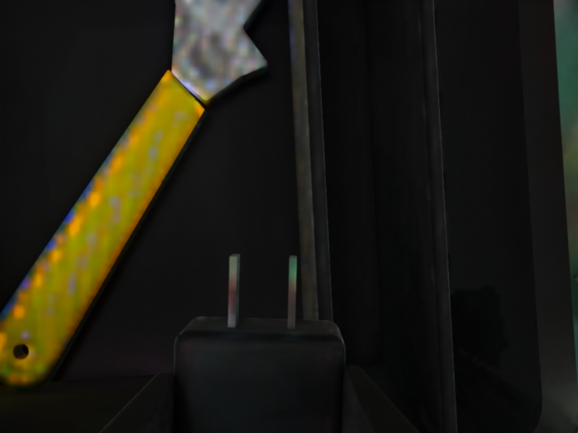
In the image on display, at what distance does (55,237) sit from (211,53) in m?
0.098

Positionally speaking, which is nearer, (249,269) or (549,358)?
(549,358)

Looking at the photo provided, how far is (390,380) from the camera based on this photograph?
21.4 cm

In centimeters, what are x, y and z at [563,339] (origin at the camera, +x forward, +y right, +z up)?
(15.2, 7.6, -3.4)

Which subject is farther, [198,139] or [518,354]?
[198,139]

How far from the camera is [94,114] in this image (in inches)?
9.31

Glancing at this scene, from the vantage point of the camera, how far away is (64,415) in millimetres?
195

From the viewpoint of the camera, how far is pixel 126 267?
23.6cm

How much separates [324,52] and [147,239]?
111 mm

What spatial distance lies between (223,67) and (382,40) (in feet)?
0.214

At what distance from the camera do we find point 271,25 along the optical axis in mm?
239

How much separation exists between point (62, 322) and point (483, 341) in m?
0.162

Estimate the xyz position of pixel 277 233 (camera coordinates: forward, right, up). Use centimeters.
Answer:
(23.8, -0.5, -0.7)

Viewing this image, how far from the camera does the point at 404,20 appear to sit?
172mm

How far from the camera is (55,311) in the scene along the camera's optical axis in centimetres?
22.3

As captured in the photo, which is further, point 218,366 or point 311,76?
point 311,76

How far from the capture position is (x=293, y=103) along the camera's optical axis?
0.230m

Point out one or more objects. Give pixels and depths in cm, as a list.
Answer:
- yellow adjustable wrench [99, 244]: 22.4 cm
